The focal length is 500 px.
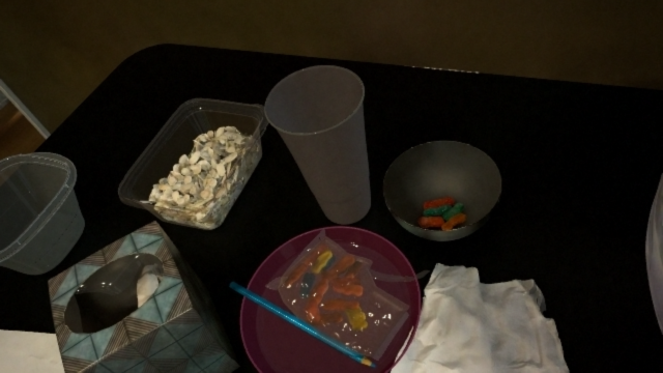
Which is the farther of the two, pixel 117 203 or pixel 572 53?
pixel 117 203

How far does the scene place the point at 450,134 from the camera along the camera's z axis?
0.65 meters

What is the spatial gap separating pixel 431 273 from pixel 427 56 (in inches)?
13.75

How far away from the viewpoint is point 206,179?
0.65 m

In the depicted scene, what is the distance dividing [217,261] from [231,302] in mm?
61

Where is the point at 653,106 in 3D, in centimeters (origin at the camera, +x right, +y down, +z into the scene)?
(39.1, -9.7, 60.8)

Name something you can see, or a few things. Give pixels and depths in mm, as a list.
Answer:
- clear candy package (315, 294): 516 mm
- tall plastic cup (317, 147): 469 mm
- small metal bowl (432, 161): 582 mm

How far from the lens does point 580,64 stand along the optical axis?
2.108 ft

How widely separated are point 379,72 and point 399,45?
49 millimetres

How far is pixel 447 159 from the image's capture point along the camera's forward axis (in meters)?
0.58

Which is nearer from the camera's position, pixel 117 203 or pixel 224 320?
pixel 224 320

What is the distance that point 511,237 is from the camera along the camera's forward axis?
53.6 centimetres

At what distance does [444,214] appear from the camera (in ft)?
1.85

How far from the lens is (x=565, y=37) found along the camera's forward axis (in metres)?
0.62

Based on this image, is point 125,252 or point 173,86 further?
point 173,86

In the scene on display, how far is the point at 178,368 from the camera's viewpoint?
448 millimetres

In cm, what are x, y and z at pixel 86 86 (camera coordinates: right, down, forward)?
(-60.5, -24.7, 123.6)

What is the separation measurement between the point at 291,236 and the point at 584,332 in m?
0.32
